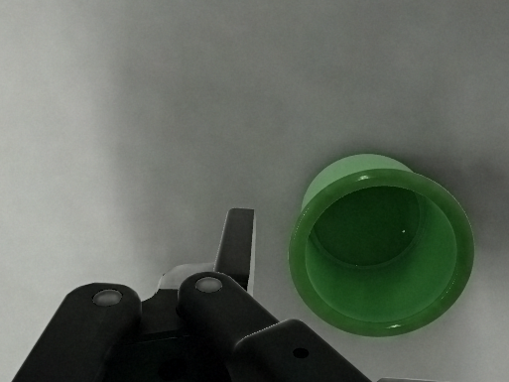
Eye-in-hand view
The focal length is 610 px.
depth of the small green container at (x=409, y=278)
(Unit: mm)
204 millimeters

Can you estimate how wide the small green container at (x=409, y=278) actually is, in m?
0.055 meters

